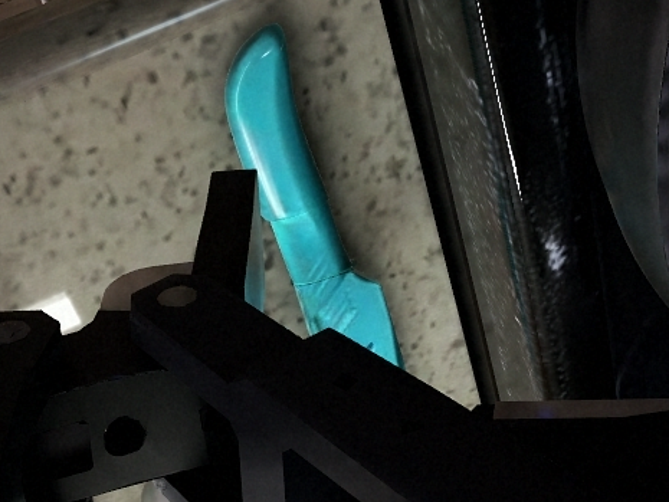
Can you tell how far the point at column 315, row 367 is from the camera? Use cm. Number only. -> 9.4
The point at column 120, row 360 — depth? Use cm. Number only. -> 11.3
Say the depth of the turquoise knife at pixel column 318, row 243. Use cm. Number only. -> 32.5
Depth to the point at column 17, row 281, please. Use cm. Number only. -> 30.2
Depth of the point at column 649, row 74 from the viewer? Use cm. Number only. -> 20.3
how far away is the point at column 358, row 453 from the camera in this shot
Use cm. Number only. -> 8.4
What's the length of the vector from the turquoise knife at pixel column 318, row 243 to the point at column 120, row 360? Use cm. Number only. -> 21.3
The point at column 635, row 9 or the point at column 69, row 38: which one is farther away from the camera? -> point at column 69, row 38
